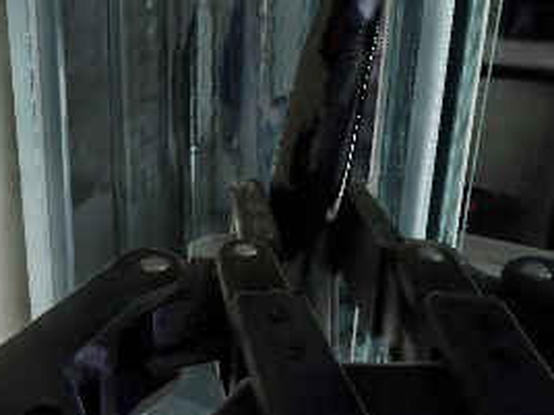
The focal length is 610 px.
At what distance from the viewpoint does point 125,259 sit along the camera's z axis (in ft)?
0.393

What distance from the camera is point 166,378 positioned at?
12.4 centimetres

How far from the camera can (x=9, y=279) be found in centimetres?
31.6

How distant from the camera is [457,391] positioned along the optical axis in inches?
3.78

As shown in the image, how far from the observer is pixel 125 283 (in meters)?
0.112

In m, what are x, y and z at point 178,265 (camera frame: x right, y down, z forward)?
(-0.020, 0.011, 0.120)

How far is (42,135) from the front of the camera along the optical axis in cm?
24.6

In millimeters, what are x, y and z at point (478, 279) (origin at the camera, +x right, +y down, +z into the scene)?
(39, 13, 135)

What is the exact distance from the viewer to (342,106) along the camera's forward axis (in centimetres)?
15.0

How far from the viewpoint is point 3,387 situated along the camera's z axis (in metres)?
0.084

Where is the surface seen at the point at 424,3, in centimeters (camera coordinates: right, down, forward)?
(4.2, -5.9, 17.8)

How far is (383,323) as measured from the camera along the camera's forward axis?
0.146 meters
